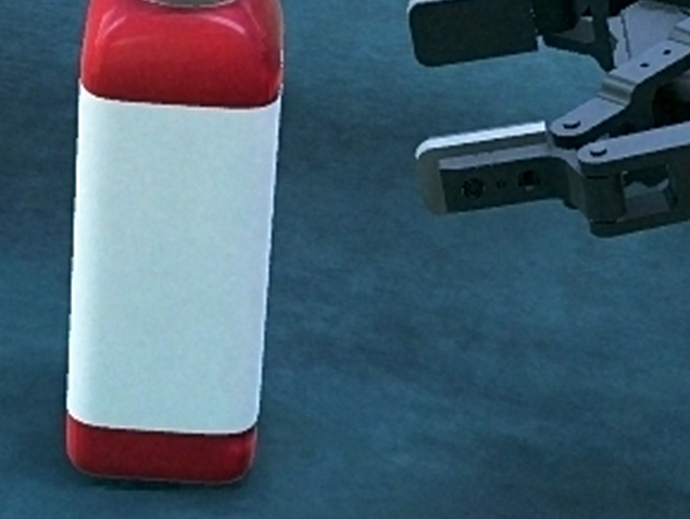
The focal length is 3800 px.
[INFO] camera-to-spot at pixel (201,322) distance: 112.4 centimetres
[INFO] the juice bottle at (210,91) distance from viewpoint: 108.6 centimetres
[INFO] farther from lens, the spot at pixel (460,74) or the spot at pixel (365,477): The spot at pixel (460,74)
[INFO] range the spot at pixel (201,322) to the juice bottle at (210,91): 7.7 centimetres
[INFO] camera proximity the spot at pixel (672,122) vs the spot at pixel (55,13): The spot at pixel (672,122)
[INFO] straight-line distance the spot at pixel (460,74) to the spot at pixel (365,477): 27.6 centimetres
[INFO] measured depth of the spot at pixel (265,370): 121.8 centimetres
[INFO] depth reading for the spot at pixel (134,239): 111.0 centimetres
